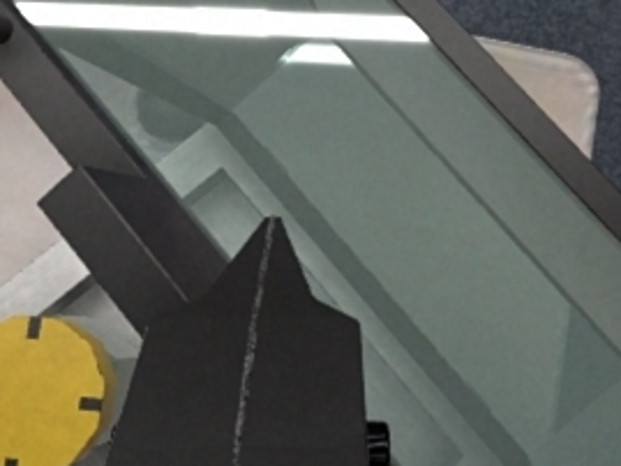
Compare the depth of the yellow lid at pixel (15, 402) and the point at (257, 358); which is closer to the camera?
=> point at (257, 358)
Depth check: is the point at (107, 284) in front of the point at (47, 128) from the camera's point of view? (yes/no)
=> yes
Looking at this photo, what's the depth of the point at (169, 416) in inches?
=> 2.9
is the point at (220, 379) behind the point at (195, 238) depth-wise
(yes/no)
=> no
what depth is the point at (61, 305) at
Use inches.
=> 14.2
